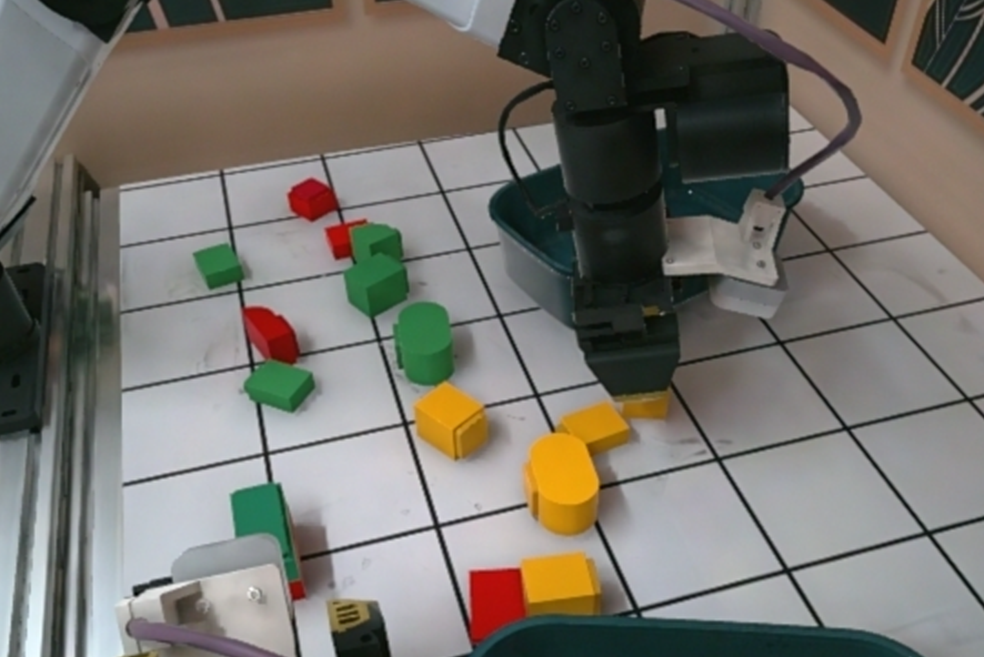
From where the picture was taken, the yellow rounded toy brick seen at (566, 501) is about 57 centimetres away.
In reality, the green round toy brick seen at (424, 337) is 4 centimetres wide.
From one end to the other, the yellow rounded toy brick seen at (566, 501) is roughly 7 centimetres.
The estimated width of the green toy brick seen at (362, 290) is 6 centimetres.
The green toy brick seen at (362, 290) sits 73 centimetres from the camera.
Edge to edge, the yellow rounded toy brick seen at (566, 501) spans 5 centimetres.
